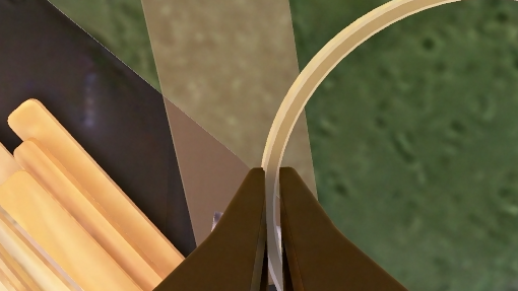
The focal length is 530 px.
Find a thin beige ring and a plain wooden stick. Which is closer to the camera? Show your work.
Thin beige ring: at (292, 106), depth ≈ 10.9 cm
Plain wooden stick: at (28, 194), depth ≈ 14.7 cm
Comparison: 10.9 < 14.7
Answer: thin beige ring
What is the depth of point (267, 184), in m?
0.111
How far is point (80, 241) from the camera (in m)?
0.149
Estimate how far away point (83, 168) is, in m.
0.149
